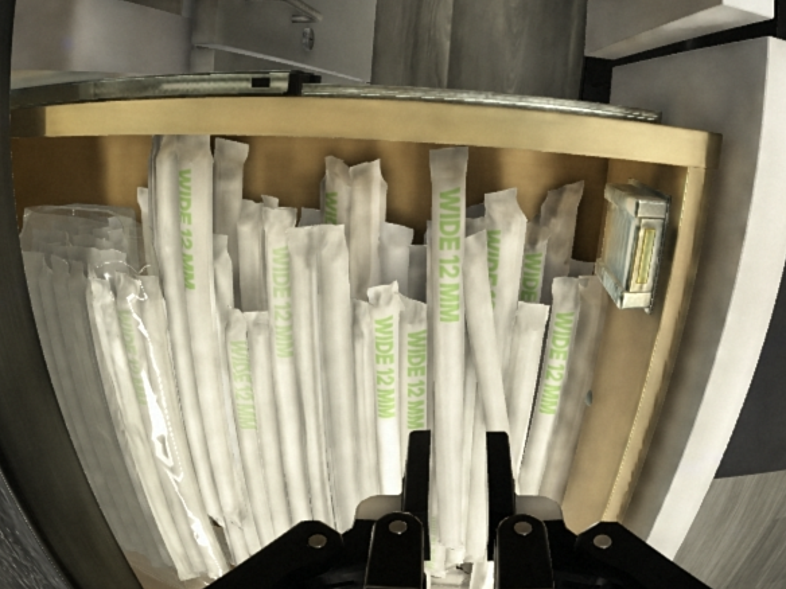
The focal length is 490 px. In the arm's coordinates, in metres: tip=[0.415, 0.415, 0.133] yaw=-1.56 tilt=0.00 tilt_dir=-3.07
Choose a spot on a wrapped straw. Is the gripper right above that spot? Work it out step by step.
Wrapped straw: at (446, 393)
Going straight down, the gripper lands at: (459, 359)
Gap right in the picture ≈ -0.006 m
Gap up in the picture ≈ -0.017 m
Picture right, in the arm's axes = (cos(yaw), sin(yaw)) = (cos(-1.56), sin(-1.56)) = (0.011, -1.000)
Picture up, in the arm's axes = (-sin(yaw), cos(yaw)) = (1.000, 0.011)
Move = gap right × picture right + gap up × picture up = -0.006 × (0.011, -1.000) + (-0.017) × (1.000, 0.011) = (-0.017, 0.006) m
New position = tip + move = (0.415, 0.415) + (-0.017, 0.006) = (0.398, 0.421) m
Length of the move = √((-0.017)² + 0.006²) = 0.018 m
Lined up (within 0.02 m)? 0.018 < 0.02, so yes
